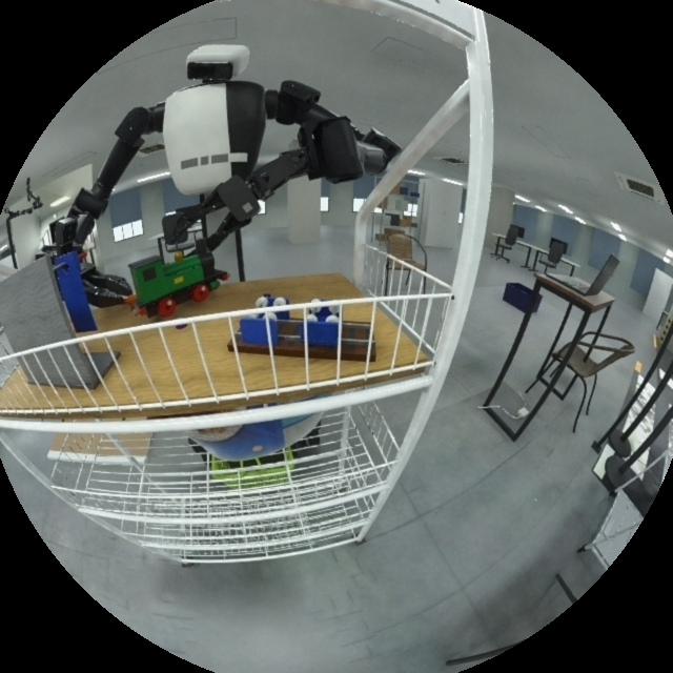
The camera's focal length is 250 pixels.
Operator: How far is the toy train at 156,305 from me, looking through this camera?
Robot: 29.0 cm
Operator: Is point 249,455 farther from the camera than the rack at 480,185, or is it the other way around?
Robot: point 249,455
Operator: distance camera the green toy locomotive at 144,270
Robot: 25.0 cm
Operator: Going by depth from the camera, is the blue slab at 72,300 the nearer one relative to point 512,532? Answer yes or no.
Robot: yes
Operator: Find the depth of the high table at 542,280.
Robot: 86.2 cm
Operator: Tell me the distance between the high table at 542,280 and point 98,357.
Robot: 146.3 cm
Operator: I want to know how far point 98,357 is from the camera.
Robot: 20.5 cm
